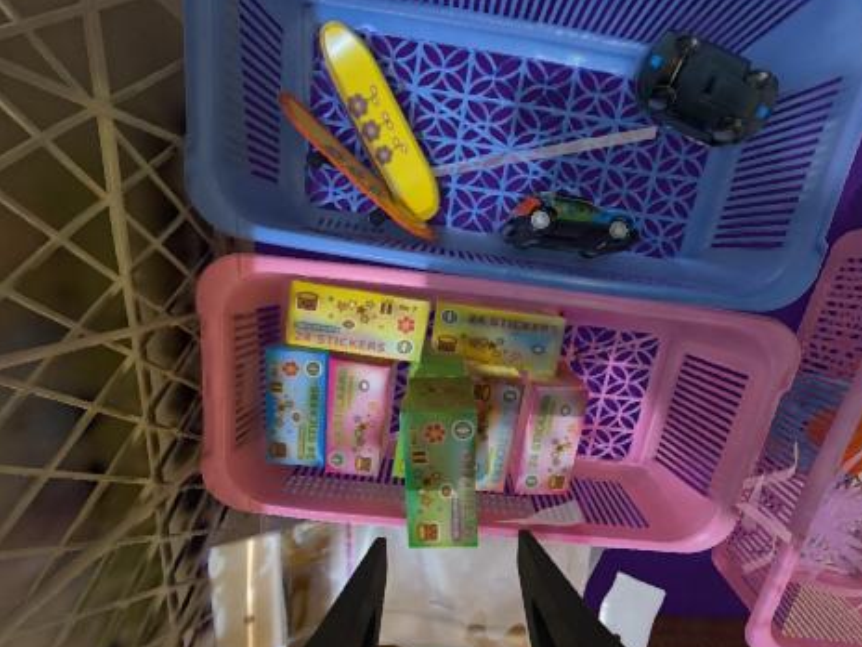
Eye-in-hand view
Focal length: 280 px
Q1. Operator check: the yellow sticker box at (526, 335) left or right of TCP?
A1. Right

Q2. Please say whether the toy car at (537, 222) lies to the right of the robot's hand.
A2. Yes

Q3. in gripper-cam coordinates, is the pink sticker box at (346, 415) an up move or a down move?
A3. Up

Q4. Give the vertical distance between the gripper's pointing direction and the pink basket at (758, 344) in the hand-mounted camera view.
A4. 5.2 centimetres up

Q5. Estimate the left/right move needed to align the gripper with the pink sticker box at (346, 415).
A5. 5.4 centimetres to the left

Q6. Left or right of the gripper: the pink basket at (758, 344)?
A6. Right

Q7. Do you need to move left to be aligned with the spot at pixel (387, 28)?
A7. Yes

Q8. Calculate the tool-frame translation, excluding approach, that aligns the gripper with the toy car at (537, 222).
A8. 4.2 centimetres to the right; 10.9 centimetres up

